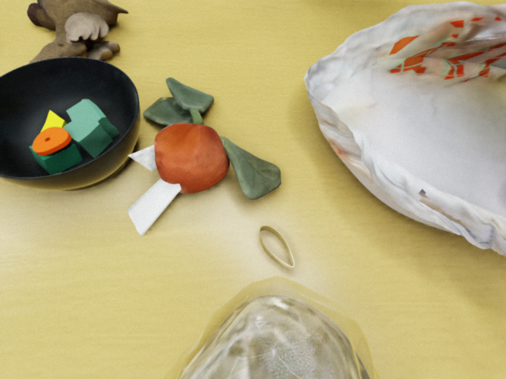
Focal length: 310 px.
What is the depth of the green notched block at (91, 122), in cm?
35.8
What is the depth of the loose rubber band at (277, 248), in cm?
31.6
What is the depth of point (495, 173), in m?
0.388
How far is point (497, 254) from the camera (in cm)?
33.6
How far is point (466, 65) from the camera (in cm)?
48.7
